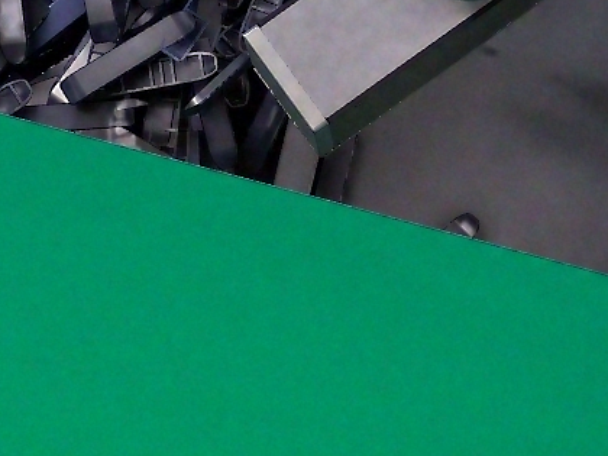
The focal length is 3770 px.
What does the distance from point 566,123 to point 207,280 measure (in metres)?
0.493

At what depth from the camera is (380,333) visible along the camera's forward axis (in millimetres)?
1048

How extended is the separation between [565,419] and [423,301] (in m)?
0.051

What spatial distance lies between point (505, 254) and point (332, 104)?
0.807 feet

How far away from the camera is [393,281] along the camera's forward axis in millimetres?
1050

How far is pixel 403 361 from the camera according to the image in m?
1.047

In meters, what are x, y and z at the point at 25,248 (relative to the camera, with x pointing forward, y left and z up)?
(1.055, 0.078, -0.006)

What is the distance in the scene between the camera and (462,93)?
1526mm

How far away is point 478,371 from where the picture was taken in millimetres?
1046

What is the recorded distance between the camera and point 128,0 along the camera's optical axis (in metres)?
1.516

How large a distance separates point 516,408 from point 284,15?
0.281 meters

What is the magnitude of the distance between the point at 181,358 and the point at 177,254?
0.096 ft

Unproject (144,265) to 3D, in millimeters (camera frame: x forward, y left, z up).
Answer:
(1053, 45, -10)

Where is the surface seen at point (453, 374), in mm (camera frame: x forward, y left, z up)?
(1046, -42, -41)

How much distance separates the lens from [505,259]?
1049mm

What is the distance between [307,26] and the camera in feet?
4.227

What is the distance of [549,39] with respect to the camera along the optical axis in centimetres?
152.7
